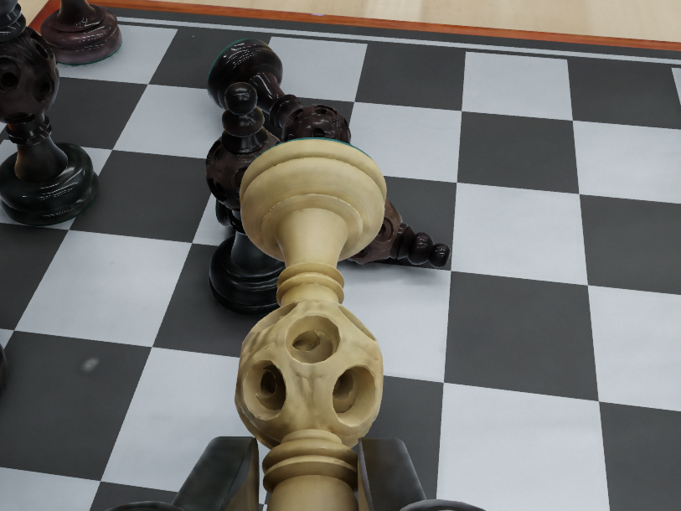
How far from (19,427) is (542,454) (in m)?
0.129

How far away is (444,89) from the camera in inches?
11.71

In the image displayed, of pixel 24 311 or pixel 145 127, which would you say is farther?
pixel 145 127

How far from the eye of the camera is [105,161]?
268 millimetres

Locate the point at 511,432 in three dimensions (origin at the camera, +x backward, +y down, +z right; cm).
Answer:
(-19.8, 4.4, 4.2)

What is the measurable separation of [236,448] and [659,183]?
19.7 cm

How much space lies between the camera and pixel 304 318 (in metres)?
0.128

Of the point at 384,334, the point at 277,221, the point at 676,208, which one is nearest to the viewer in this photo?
the point at 277,221

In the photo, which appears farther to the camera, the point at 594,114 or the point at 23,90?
the point at 594,114

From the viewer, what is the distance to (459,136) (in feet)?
0.911

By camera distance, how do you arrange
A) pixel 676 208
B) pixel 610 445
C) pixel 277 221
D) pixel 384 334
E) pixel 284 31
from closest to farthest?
1. pixel 277 221
2. pixel 610 445
3. pixel 384 334
4. pixel 676 208
5. pixel 284 31

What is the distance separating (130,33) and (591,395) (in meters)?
0.230

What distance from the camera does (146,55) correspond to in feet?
1.024

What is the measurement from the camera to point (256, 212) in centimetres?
15.3

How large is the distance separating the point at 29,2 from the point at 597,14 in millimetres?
274

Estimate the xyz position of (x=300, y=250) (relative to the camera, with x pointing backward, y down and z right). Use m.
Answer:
(-0.146, -0.001, -0.007)

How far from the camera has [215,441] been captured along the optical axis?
0.117m

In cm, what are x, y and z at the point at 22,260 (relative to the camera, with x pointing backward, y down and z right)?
(-23.6, 0.1, -9.5)

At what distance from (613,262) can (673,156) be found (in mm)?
59

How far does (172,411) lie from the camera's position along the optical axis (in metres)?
0.201

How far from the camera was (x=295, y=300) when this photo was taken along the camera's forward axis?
139 mm

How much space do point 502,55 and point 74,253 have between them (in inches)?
7.12

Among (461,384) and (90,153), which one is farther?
(90,153)
